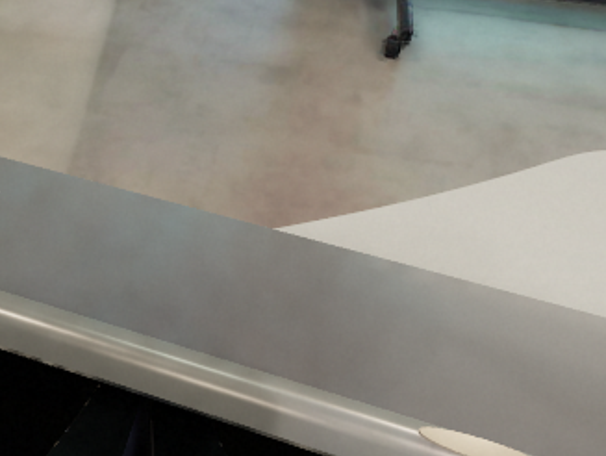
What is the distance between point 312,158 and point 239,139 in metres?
0.170

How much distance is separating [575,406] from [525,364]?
25 millimetres

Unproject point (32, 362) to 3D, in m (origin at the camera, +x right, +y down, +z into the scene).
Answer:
(-0.104, 0.051, 0.240)

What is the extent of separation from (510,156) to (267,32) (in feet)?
2.436

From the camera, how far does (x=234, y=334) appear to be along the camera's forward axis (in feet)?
0.299

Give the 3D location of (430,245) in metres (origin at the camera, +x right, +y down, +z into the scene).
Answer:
(0.063, 0.008, 0.338)

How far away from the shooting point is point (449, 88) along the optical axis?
5.659 feet

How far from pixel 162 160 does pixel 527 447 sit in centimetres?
134.9

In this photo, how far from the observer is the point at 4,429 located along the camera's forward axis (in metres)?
0.221

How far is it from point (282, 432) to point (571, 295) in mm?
285

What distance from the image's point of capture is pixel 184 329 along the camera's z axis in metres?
0.086

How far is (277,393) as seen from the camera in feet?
0.246

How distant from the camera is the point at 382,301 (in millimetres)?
163

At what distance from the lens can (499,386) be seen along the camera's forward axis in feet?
0.347

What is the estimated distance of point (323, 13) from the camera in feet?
6.320

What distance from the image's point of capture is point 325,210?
134.0cm

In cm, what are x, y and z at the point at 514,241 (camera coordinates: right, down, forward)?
(10.6, 0.6, 34.9)
